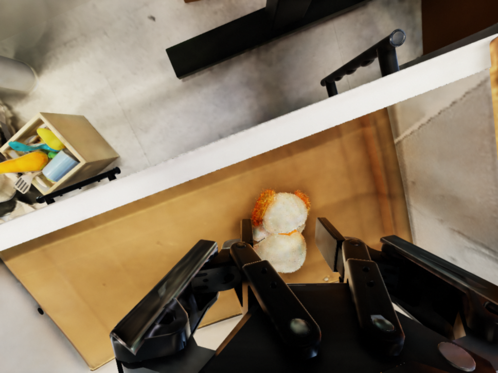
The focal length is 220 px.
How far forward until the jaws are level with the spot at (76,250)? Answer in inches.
Estimated 0.5 inches.
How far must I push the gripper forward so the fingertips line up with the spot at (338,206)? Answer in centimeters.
1.6 centimeters from the fingertips.
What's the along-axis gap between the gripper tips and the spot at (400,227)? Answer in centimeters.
Close to 1.1 centimeters.
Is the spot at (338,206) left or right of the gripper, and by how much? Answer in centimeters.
Just about 4.9 centimeters right.
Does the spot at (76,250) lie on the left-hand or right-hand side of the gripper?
The answer is left.
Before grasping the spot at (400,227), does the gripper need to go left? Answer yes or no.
No
